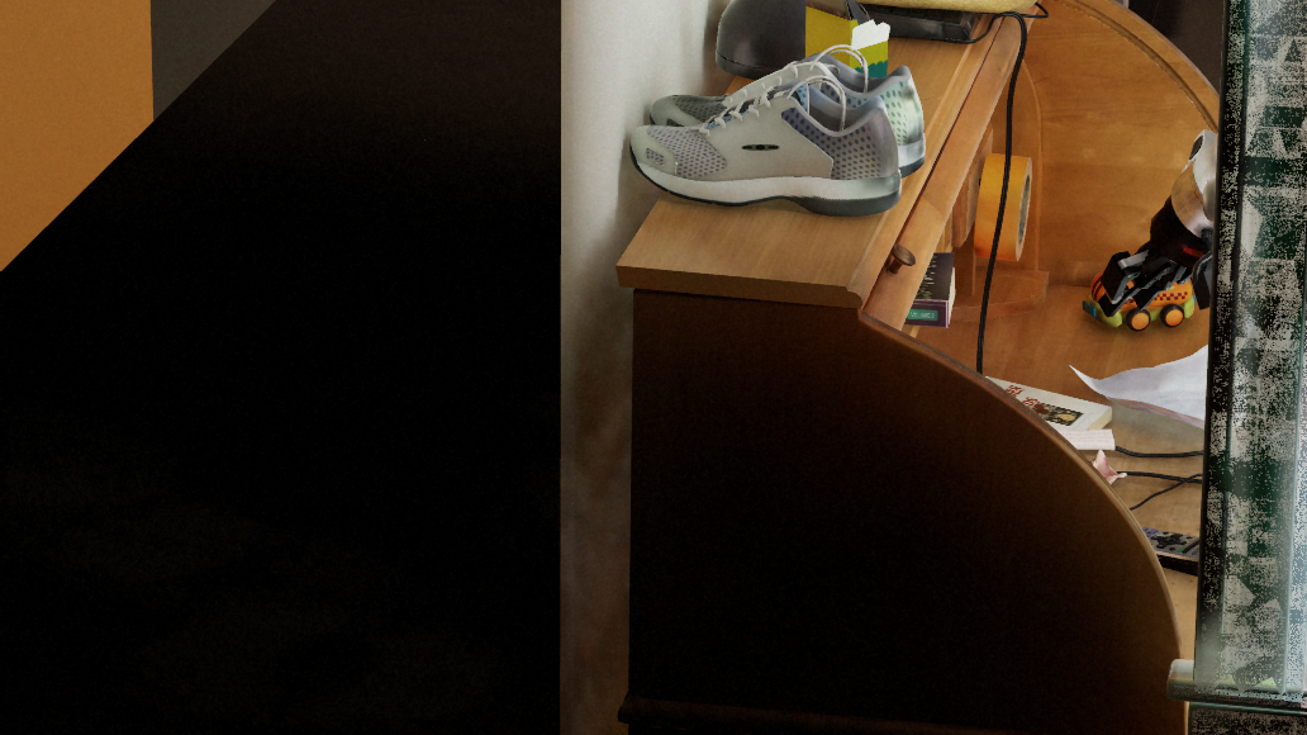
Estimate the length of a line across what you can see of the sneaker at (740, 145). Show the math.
True span ≈ 26.0 cm
Endpoints: (629, 145), (897, 145)
Apparent span = 897 − 629 = 268 px
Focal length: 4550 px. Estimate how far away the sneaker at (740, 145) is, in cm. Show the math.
Depth = focal length × true span / apparent span = 4550 × 26.0 / 268 = 441.4 cm
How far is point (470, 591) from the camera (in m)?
6.27
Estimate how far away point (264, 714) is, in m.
5.89
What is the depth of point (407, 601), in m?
6.24
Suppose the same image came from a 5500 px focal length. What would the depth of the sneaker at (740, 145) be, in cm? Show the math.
Depth = focal length × true span / apparent span = 5500 × 26.0 / 268 = 533.6 cm
